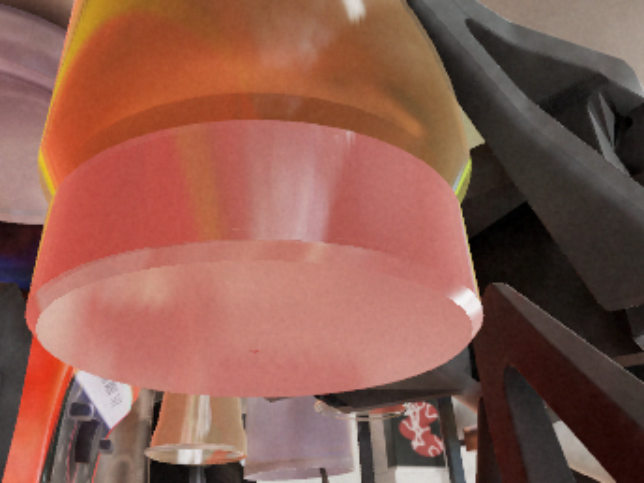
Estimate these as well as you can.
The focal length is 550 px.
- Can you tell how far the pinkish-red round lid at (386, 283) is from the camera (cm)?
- 8 centimeters.
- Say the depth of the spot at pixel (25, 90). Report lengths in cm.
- 21 centimeters.
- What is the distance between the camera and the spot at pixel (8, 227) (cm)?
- 33 centimeters.
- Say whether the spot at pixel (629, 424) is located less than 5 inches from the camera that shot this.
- Yes.
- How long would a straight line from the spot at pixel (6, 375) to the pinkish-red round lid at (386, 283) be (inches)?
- 3 inches.
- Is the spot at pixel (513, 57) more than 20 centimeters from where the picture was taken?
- No.
